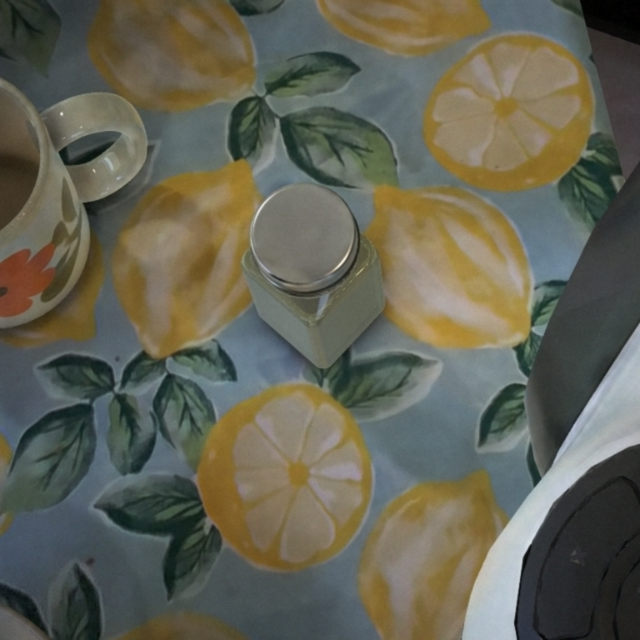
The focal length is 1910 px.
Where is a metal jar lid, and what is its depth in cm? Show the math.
Location: (290, 233)
Edges: (305, 182), (305, 294)
Apparent size = 294 − 182 = 112 px
Real size ≈ 4.3 cm
Depth = focal length × real size / apparent size = 1910 × 4.3 / 112 = 73.3 cm
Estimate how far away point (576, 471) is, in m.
0.360
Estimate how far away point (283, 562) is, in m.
0.806
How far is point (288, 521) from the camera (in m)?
0.812
